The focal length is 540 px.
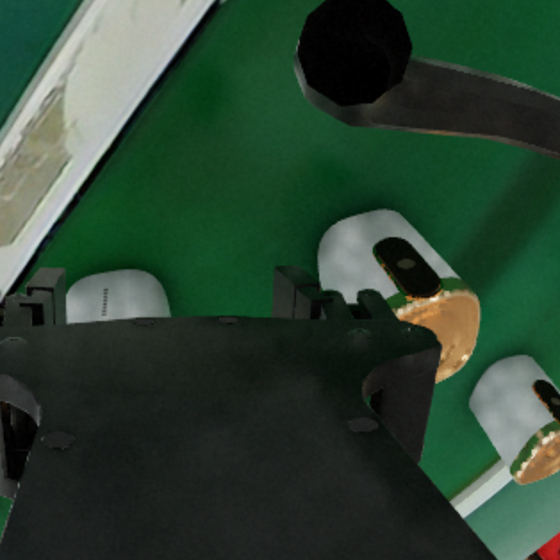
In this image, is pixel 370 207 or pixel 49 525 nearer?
pixel 49 525

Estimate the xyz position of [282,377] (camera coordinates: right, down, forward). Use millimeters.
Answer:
(1, 15, 82)

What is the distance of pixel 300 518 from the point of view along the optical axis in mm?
50

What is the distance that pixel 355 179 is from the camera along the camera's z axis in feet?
0.829

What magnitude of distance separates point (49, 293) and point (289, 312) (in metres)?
0.063

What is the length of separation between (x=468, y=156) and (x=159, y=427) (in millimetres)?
240

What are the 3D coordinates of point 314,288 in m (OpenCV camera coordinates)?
(0.009, 0.002, 0.143)

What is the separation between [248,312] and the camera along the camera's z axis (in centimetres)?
28.0

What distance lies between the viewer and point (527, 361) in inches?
14.05

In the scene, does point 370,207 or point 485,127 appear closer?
point 485,127

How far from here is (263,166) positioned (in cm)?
23.7

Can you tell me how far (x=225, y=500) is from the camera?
0.171ft

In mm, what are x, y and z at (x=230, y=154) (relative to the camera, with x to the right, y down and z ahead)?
(-21, -54, 230)

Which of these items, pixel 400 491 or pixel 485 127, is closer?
pixel 485 127

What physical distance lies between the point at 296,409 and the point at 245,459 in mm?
14

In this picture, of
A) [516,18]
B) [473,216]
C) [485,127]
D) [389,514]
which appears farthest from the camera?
[473,216]

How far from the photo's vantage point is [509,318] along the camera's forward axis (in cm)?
34.0

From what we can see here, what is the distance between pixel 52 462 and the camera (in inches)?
2.15

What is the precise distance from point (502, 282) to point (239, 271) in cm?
16.5

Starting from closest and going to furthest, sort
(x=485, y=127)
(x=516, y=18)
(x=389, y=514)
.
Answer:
(x=485, y=127)
(x=389, y=514)
(x=516, y=18)

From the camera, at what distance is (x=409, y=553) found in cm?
4.5

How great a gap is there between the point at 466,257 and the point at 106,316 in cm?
19.5

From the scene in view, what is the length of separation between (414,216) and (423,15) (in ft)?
0.325
